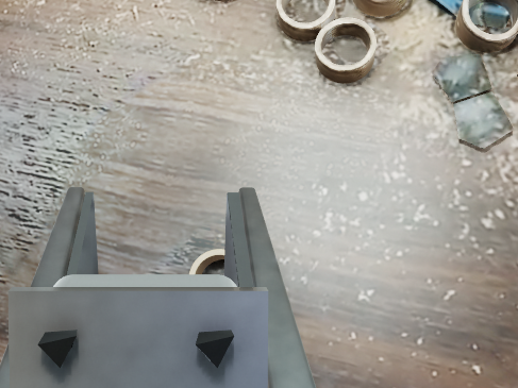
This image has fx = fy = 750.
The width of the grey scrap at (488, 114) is 1.7 cm.
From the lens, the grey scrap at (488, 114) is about 24.8 cm away.
